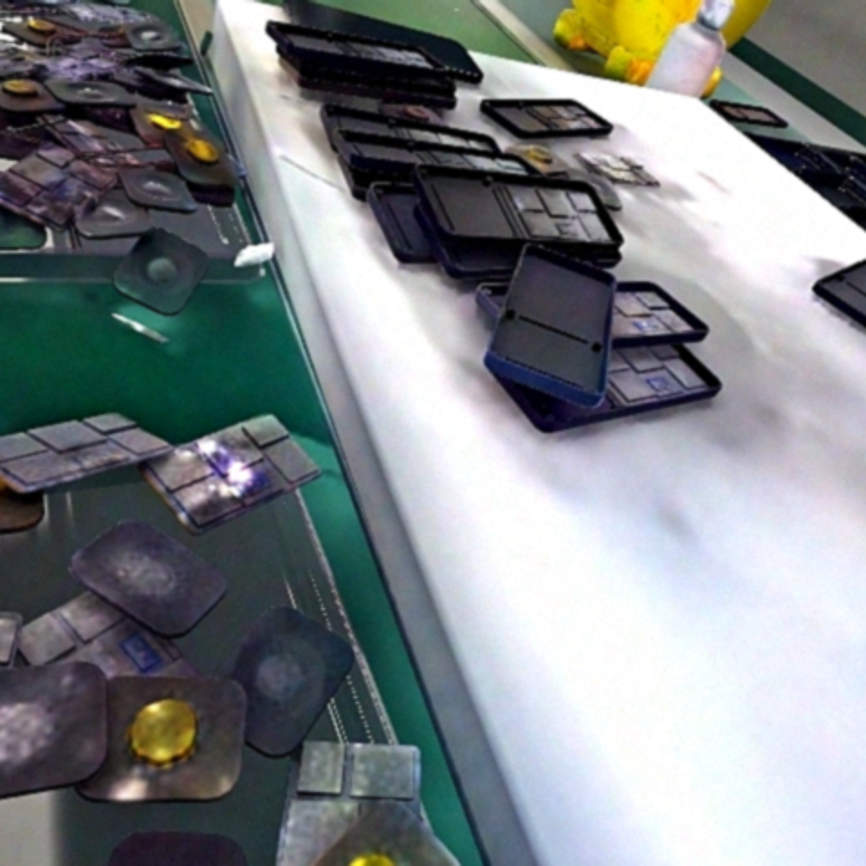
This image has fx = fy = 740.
Q1. width of the dark rounded-square tile at (x=143, y=554)? Tell me briefly.
A1. I'd put it at 2 in.

Q2. In this picture, how far from the camera is the dark rounded-square tile at (x=143, y=554)? Tell me briefly.
A2. I'd estimate 11 in.

Q3. I'm trying to tell which is farther from the camera, the rectangular panelled slab at (x=255, y=462) or the black casing at (x=865, y=282). Tell me briefly.
A3. the black casing

Q4. The black casing at (x=865, y=282) to the dark rounded-square tile at (x=143, y=554), how far? Tell me briefly.
A4. My estimate is 22 in.

